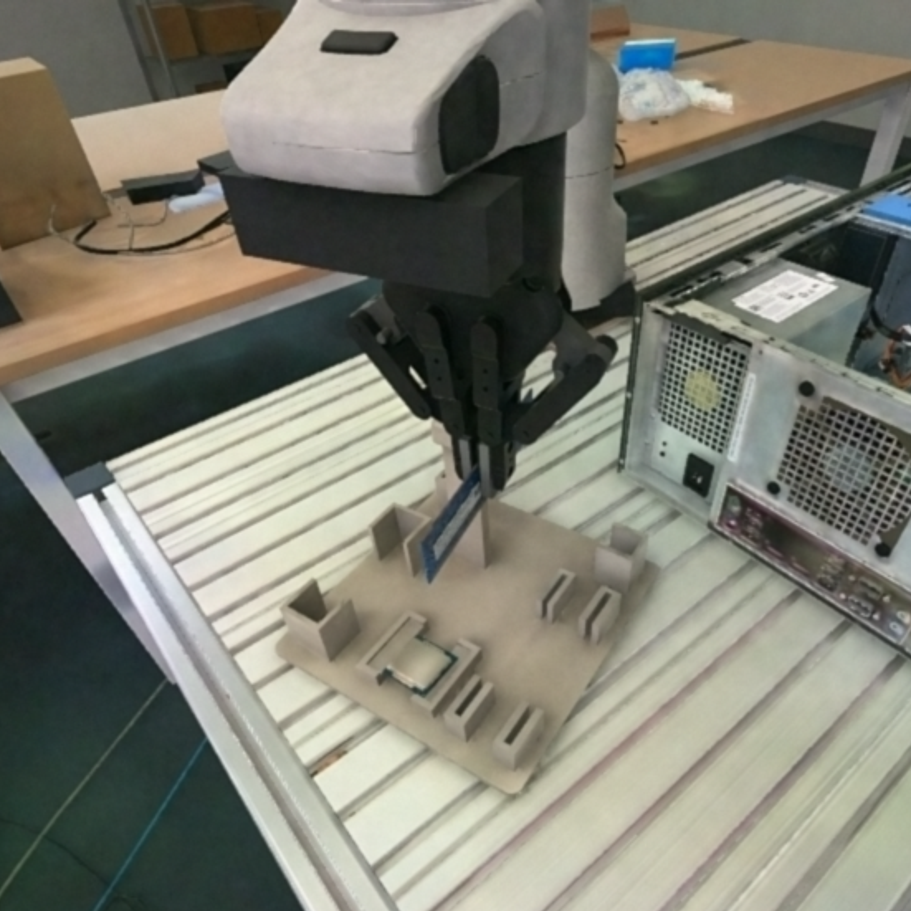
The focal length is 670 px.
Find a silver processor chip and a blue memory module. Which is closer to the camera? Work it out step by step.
Silver processor chip: pixel (405, 668), depth ~ 45.0 cm
Blue memory module: pixel (432, 544), depth ~ 31.4 cm
Comparison: 31.4 < 45.0
Answer: blue memory module
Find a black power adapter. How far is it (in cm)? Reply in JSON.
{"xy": [166, 190], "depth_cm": 133.0}
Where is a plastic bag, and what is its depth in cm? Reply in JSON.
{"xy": [655, 101], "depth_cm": 153.8}
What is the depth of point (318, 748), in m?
0.435
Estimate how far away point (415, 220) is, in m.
0.187
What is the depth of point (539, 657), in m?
0.469
